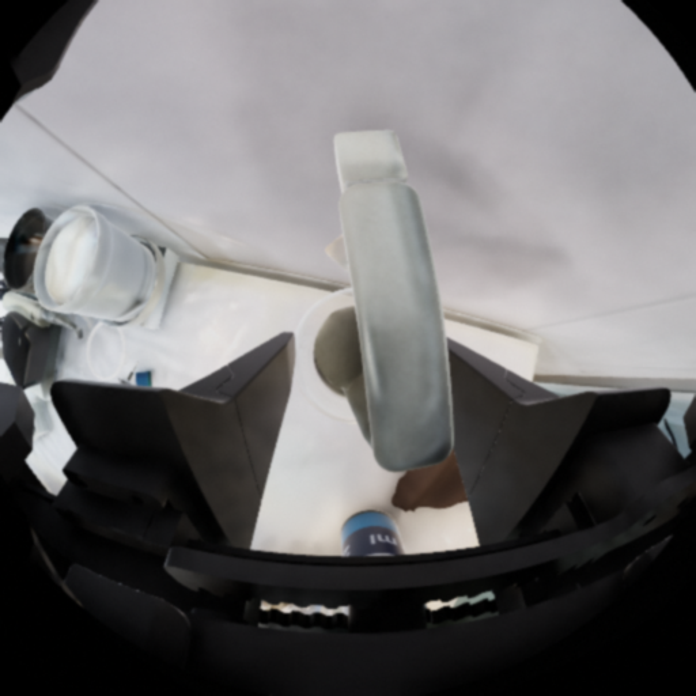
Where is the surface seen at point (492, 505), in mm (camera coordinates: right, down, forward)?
(36, 40, 67)

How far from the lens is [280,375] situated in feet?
0.300

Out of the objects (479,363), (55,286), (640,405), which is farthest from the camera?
(55,286)

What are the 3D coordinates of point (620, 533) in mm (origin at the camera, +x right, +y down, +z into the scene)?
(40, 27, 28)

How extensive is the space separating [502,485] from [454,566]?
0.140ft

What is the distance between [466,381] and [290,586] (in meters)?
0.070

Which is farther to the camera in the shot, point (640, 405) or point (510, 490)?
point (510, 490)

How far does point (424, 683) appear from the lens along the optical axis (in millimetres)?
12

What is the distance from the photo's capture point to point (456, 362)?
8.9 cm

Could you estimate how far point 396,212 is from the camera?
57mm

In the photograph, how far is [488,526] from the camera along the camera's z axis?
0.068 m

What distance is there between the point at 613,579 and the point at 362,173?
75mm

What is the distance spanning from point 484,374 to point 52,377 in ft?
1.379

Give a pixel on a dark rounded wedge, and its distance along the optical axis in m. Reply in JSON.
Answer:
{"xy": [31, 347], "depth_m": 0.206}

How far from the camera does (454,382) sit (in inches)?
3.57

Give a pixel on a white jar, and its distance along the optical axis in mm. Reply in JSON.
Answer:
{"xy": [109, 283], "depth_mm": 175}

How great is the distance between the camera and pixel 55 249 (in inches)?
6.16

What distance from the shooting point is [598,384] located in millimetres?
408

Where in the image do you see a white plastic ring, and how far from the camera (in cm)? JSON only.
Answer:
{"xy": [123, 359], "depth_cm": 25.2}

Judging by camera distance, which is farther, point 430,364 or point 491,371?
point 491,371
